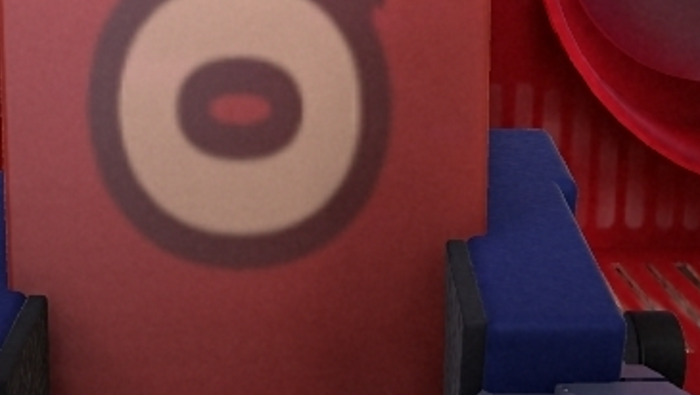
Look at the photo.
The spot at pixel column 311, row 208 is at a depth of 79 mm.
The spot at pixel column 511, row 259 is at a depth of 76 mm.
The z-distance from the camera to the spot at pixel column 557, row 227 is 81 mm.
